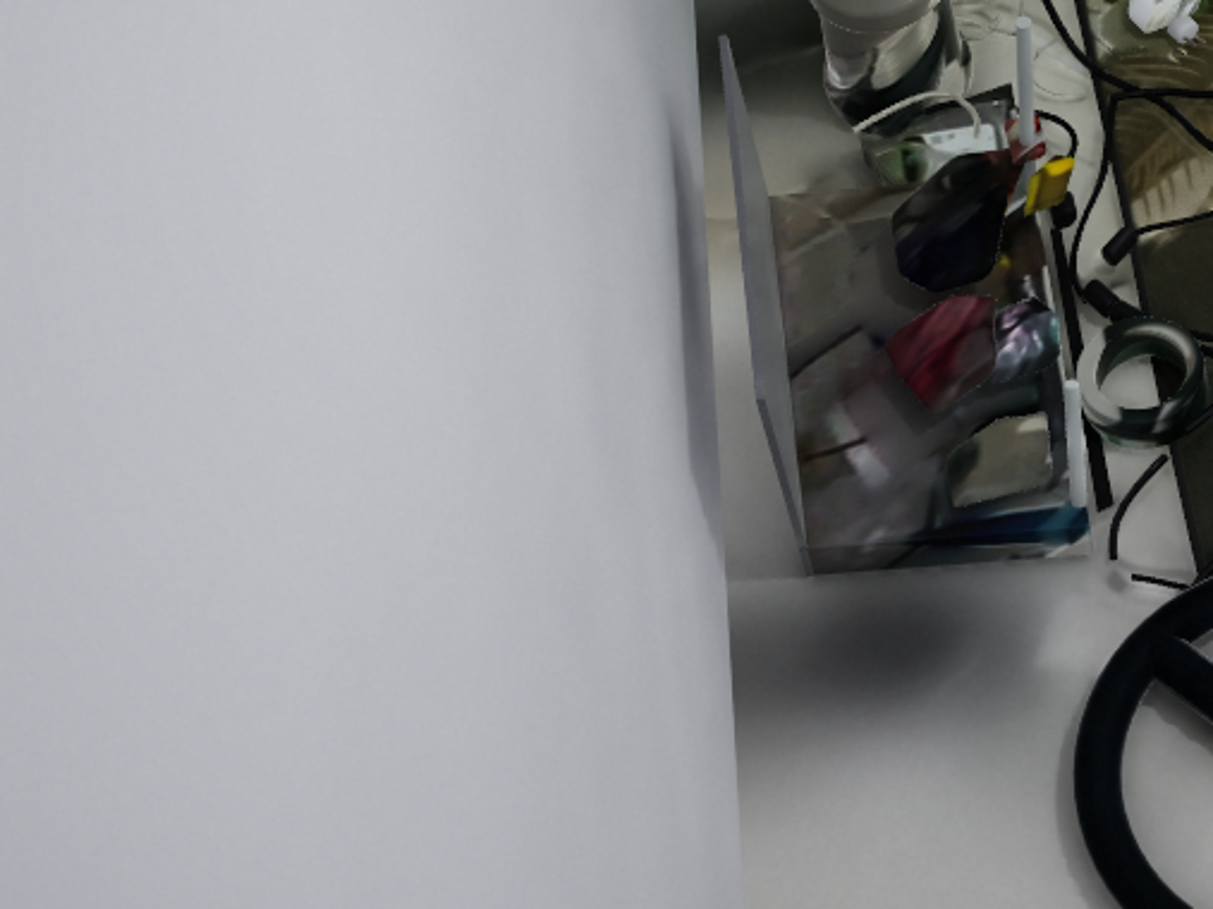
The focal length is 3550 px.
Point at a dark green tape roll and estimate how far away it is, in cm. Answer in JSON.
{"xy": [1118, 343], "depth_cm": 322.4}
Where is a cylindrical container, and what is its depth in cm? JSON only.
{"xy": [884, 53], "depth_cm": 335.1}
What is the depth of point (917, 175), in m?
3.361
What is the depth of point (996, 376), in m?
3.174
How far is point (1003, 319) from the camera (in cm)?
320.1
